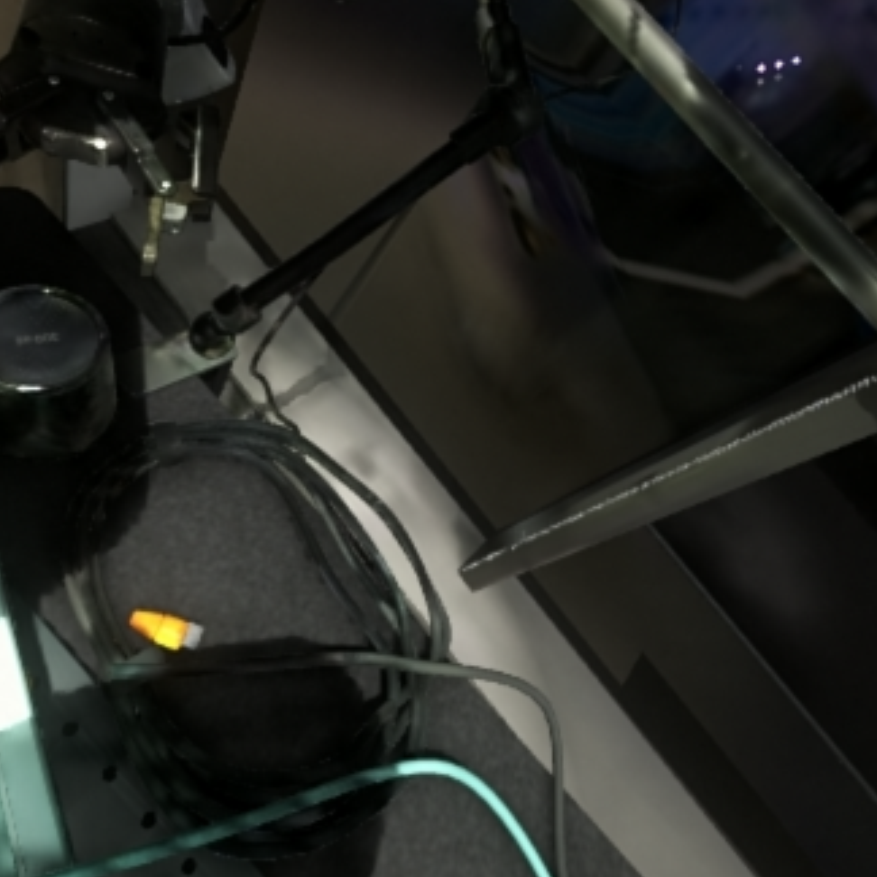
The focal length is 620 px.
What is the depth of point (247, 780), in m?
0.272
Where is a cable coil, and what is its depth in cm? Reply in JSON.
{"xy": [131, 691], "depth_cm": 27.2}
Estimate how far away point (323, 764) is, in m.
0.288
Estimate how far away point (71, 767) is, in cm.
26.1
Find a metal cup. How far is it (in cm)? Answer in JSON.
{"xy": [47, 342], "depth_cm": 28.4}
